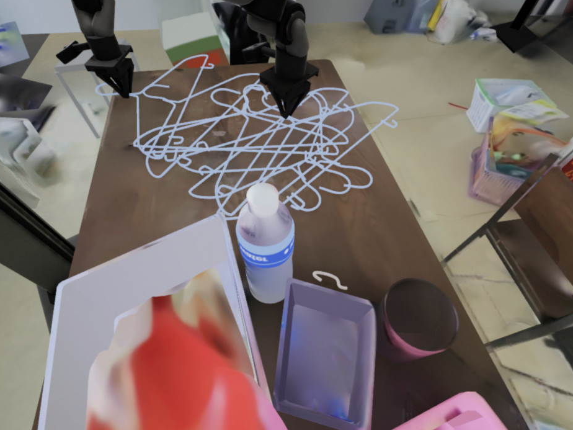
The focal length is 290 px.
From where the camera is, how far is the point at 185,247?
0.408 meters

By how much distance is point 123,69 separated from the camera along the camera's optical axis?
66.3 centimetres

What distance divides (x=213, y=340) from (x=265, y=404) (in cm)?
9.3

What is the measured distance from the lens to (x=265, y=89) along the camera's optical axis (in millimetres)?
745

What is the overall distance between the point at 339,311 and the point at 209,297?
186mm

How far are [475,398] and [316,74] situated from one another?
1.814ft

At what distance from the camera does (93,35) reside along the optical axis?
61.4cm

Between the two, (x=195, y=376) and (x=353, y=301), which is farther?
(x=353, y=301)

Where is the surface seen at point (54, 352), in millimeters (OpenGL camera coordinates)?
(-231, -137, -300)

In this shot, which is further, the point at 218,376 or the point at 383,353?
the point at 383,353

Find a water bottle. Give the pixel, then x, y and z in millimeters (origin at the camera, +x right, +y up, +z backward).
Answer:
(263, 239), at (-24, -26, -310)

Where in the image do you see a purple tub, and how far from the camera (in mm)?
(312, 321), 432 mm

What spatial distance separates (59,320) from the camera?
1.043 ft

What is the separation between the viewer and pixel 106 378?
0.290 m

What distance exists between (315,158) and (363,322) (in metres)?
0.336

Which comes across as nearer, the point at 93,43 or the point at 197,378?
the point at 197,378

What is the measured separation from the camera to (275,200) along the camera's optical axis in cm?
29.1

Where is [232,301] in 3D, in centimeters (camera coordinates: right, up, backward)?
(-8.1, -12.9, -44.6)

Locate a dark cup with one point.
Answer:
[417,311]

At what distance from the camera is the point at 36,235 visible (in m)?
0.776
